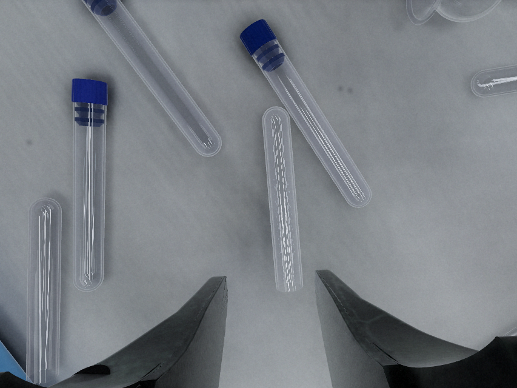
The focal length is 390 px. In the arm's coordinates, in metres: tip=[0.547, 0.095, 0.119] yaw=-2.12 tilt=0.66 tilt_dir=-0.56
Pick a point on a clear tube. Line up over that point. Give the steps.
Clear tube: at (94, 237)
Spot straight below the gripper: (272, 243)
Gap right in the picture ≈ -0.072 m
Gap up in the picture ≈ 0.010 m
Picture right, in the arm's axes = (cos(yaw), sin(yaw)) = (cos(-2.12), sin(-2.12)) = (-0.522, -0.853)
Picture up, in the arm's axes = (-sin(yaw), cos(yaw)) = (0.853, -0.522)
Move = gap right · picture right + gap up · picture up = -0.072 · (-0.522, -0.853) + 0.010 · (0.853, -0.522) = (0.046, 0.056) m
New position = tip + move = (0.547, 0.095) + (0.046, 0.056) = (0.593, 0.151) m
Length of the move = √(0.046² + 0.056²) = 0.072 m
Already lined up (within 0.02 m)? 0.072 ≥ 0.02, so no
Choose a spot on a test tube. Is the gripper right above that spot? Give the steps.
Test tube: at (496, 80)
Spot straight below the gripper: (272, 243)
Gap right in the picture ≈ 0.097 m
Gap up in the picture ≈ 0.066 m
Picture right, in the arm's axes = (cos(yaw), sin(yaw)) = (cos(-2.12), sin(-2.12)) = (-0.522, -0.853)
Picture up, in the arm's axes = (-sin(yaw), cos(yaw)) = (0.853, -0.522)
Move = gap right · picture right + gap up · picture up = 0.097 · (-0.522, -0.853) + 0.066 · (0.853, -0.522) = (0.006, -0.117) m
New position = tip + move = (0.547, 0.095) + (0.006, -0.117) = (0.553, -0.022) m
Length of the move = √(0.006² + (-0.117)²) = 0.117 m
Lined up (within 0.02 m)? 0.117 ≥ 0.02, so no
